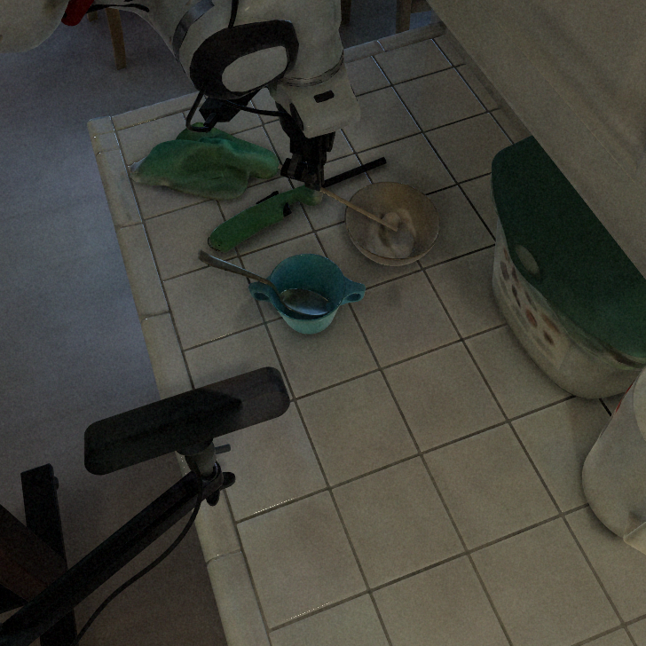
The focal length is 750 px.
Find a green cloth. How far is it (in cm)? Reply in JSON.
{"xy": [222, 158], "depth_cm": 112.2}
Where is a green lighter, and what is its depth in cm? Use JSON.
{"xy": [276, 204], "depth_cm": 106.6}
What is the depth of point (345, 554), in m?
0.803
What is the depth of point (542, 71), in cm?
46.9
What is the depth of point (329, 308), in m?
0.978
